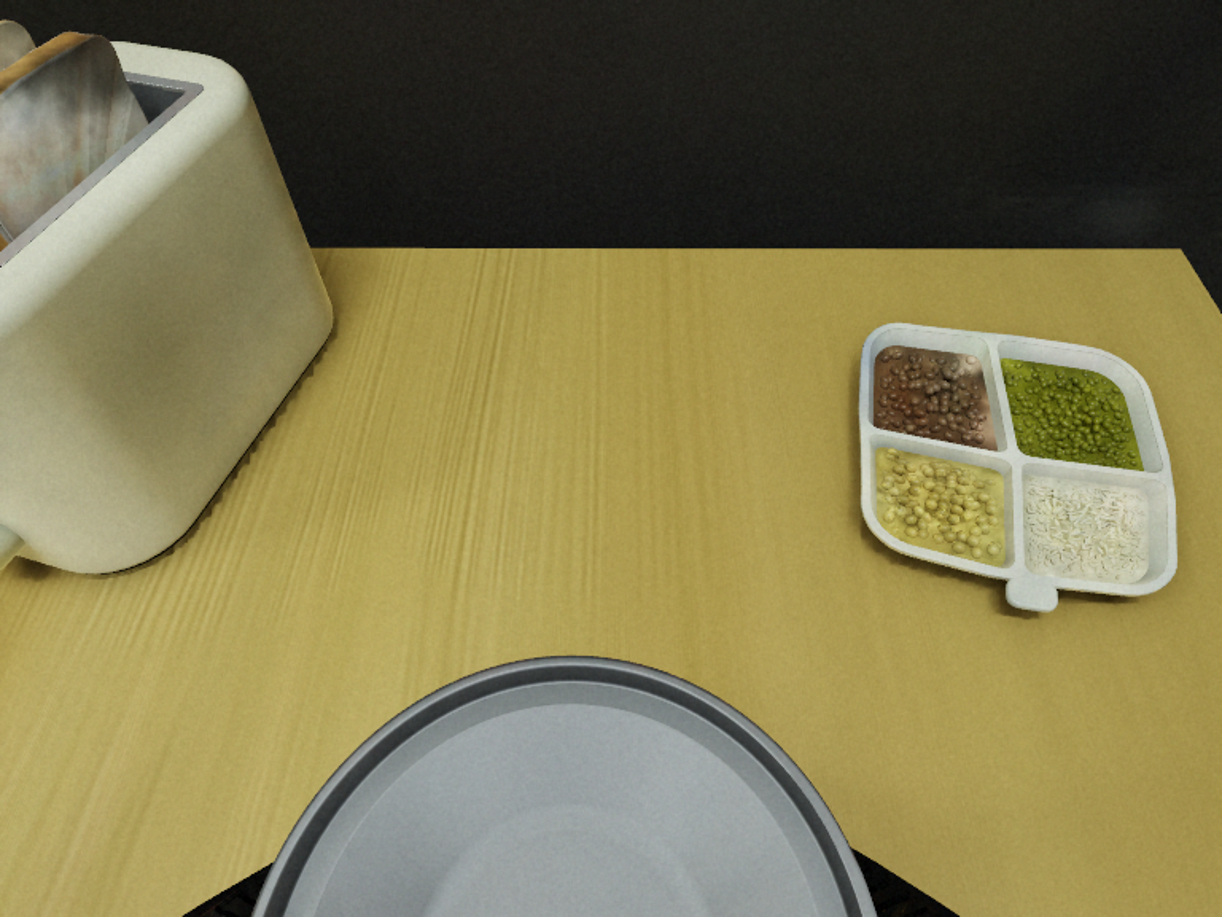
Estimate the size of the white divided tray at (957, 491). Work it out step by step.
True size ≈ 16.1 cm
Opposite edges: (861, 455), (1173, 489)
Apparent size = sqrt((1173 - 861)^2 + (489 - 455)^2) = 314 px
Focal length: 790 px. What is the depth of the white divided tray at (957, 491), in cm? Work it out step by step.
Depth = focal length * true size / apparent size = 790 * 16.1 / 314 = 40.5 cm
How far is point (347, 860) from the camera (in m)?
0.085
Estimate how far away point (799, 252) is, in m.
0.568
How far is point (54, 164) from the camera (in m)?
0.346
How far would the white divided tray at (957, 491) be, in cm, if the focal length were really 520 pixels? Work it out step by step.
Depth = focal length * true size / apparent size = 520 * 16.1 / 314 = 26.7 cm
